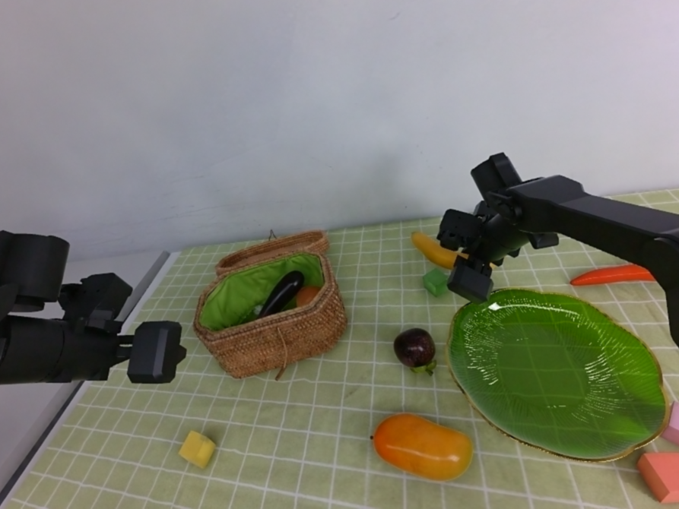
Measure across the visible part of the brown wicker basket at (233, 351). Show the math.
Physical size ≈ 25.2 cm
Edge pixels: (204, 345), (332, 271)
Apparent size = √((332 − 204)² + (345 − 271)²) = 148 px
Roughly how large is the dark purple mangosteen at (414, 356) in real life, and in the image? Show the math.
Physical size ≈ 6.9 cm
Edge pixels: (414, 327), (414, 373)
Apparent size = 373 − 327 = 46 px
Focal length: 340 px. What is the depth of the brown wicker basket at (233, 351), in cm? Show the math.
Distance = focal length × physical size ÷ apparent size = 340 × 25.2 ÷ 148 = 57.9 cm
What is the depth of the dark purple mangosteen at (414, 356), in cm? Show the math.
Distance = focal length × physical size ÷ apparent size = 340 × 6.9 ÷ 46 = 51.0 cm
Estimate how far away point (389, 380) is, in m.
0.543
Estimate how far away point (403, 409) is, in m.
0.501
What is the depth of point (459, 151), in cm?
72.2
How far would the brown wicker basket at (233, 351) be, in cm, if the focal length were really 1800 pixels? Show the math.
Distance = focal length × physical size ÷ apparent size = 1800 × 25.2 ÷ 148 = 306.5 cm
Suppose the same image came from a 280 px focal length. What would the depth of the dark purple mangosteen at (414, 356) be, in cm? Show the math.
Distance = focal length × physical size ÷ apparent size = 280 × 6.9 ÷ 46 = 42.0 cm
